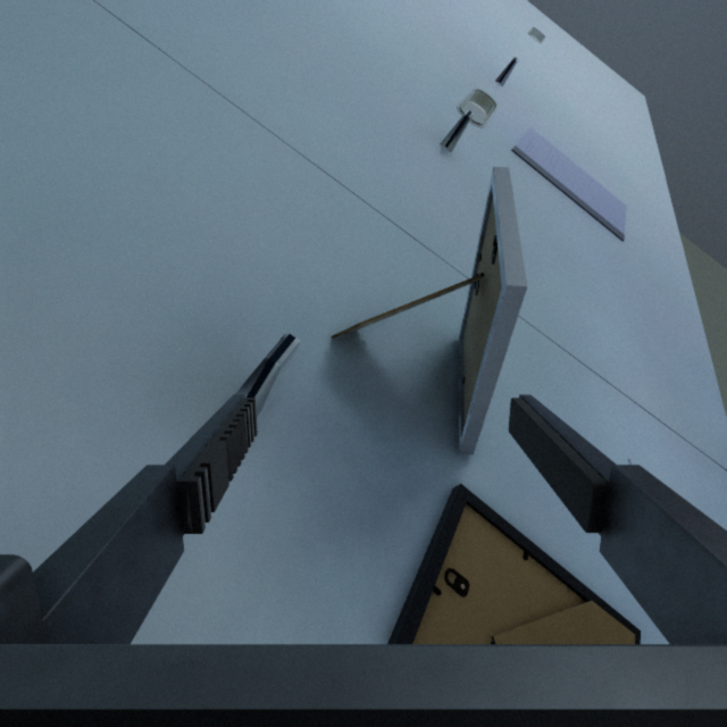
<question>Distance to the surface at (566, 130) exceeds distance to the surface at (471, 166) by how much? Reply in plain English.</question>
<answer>About 17.3 inches.</answer>
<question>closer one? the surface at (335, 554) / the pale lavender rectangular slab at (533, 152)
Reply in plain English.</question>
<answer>The nearer one is the surface at (335, 554).</answer>
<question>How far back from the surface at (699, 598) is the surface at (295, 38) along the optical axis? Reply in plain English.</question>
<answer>That's about 27.8 inches.</answer>
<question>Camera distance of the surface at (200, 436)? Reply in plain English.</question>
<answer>It's 4.5 inches away.</answer>
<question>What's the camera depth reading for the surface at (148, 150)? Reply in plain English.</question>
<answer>Maybe 18.2 inches.</answer>
